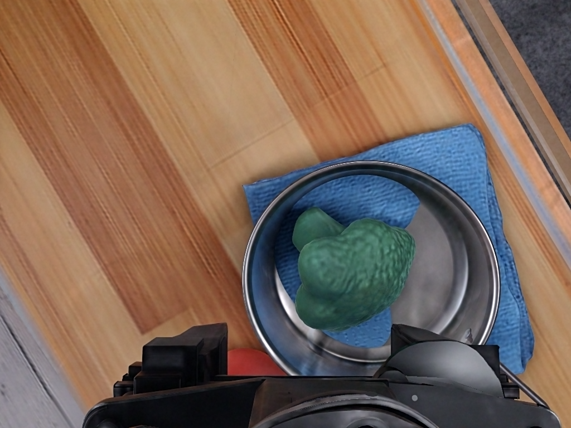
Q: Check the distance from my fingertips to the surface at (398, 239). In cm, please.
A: That's about 5.4 cm.
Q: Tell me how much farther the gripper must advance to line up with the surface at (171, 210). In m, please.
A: About 0.073 m.
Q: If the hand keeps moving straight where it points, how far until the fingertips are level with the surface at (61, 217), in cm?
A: 8.4 cm.
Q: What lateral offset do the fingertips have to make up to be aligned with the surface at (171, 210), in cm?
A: Something like 6.2 cm to the left.
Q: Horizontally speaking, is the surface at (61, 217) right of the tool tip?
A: Nope.
